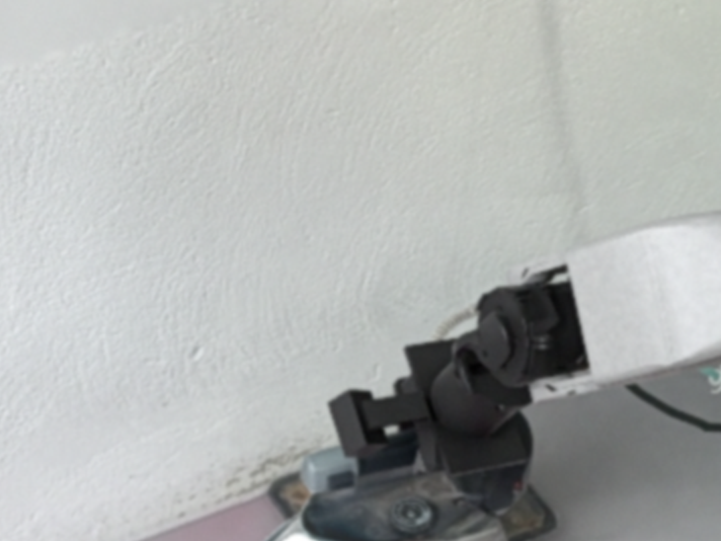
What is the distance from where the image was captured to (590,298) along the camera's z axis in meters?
0.976

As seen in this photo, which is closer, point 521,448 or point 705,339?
point 705,339

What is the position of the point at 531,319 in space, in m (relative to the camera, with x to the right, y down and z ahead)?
(0.110, 0.031, 1.001)

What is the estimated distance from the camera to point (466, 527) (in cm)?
120.5

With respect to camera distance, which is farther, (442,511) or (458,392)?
(442,511)

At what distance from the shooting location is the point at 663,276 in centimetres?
94.4

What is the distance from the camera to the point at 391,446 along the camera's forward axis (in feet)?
3.870

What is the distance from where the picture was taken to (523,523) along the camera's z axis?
4.454ft

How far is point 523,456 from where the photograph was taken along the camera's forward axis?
112.5cm

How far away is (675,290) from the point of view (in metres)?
0.940

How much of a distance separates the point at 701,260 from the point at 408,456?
1.101ft

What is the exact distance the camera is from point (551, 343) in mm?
989

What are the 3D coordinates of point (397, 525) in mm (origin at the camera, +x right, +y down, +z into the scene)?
(29, 197, 1192)

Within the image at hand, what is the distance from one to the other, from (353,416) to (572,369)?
0.158 m

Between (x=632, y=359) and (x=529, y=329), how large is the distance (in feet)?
0.237

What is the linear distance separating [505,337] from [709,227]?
0.495ft

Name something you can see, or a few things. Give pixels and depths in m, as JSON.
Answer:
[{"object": "black iron power cord", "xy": [715, 428], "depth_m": 1.370}]

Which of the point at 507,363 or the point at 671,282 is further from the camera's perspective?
the point at 507,363
